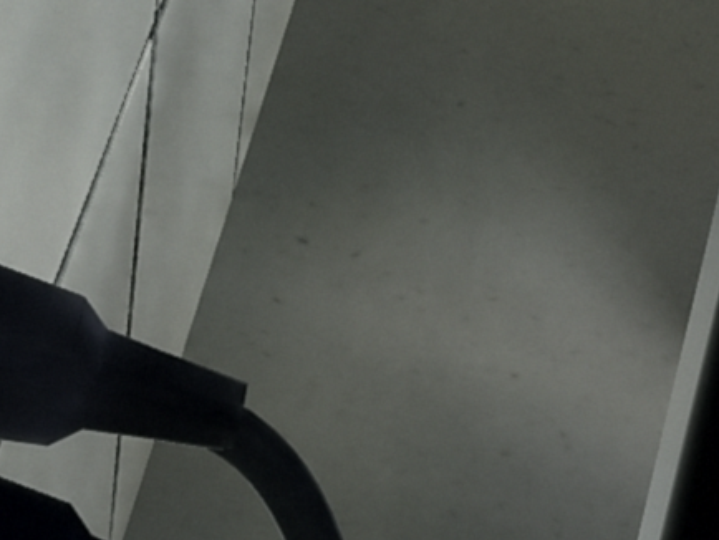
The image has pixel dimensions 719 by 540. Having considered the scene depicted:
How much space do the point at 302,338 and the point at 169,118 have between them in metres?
0.180

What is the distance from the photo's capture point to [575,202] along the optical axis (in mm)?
1073

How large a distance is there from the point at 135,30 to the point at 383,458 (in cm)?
25.9

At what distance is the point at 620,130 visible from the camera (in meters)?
1.111

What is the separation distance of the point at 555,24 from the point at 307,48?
101 mm

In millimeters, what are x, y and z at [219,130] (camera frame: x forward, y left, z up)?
(964, 44, 44)

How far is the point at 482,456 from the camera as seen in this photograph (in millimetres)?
960

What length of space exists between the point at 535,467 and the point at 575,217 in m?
0.136

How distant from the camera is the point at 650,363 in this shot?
39.61 inches

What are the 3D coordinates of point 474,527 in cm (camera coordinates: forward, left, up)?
(93.3, -3.5, -7.9)

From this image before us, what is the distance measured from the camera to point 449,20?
3.792 ft

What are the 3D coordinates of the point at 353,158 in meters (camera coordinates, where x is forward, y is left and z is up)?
(1.078, 0.002, 0.040)

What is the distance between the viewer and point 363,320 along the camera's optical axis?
3.303 ft

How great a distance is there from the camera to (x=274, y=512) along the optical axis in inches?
17.39

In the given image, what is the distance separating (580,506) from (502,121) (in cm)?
20.6

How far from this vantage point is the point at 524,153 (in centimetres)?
109.3

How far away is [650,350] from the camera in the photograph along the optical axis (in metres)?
1.012

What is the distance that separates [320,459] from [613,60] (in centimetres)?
26.4
